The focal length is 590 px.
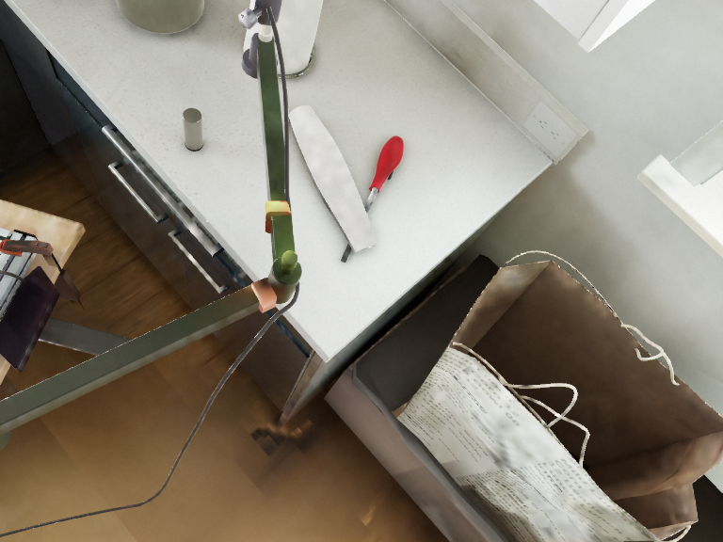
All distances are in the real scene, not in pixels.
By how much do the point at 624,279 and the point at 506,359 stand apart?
31.3cm

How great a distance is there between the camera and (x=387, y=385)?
140.9 centimetres

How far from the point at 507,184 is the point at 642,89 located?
28.4 cm

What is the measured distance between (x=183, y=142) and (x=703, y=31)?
85.6 centimetres

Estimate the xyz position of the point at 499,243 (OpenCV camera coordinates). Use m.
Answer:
(0.361, -0.073, 1.541)

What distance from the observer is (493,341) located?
4.198 ft

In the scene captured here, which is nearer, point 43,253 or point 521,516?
point 43,253

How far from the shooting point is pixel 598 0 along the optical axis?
1.925 ft

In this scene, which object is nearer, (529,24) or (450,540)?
(529,24)

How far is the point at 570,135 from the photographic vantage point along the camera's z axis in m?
1.143

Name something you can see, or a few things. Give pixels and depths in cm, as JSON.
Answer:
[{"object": "brown open container", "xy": [623, 413], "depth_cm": 114.6}, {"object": "metallic cylinder", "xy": [194, 121], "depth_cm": 97.2}, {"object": "red-handled utensil", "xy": [390, 151], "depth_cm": 110.1}]

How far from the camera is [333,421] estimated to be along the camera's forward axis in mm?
1819

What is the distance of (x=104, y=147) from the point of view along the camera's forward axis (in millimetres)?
1309

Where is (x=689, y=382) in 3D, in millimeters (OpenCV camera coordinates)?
(747, 254, 1341)

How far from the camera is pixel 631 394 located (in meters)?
1.077

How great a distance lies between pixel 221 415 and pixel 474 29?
125.8 cm

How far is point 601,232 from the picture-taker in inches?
49.87
